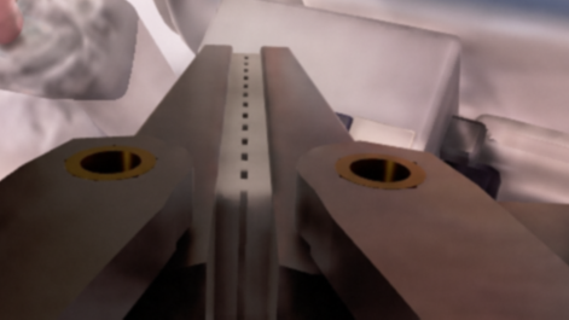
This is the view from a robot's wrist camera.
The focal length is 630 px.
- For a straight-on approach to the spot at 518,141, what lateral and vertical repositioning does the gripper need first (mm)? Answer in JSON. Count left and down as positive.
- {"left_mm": -65, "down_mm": 19}
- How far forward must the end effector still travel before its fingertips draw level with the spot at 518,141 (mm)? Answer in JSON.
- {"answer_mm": 42}
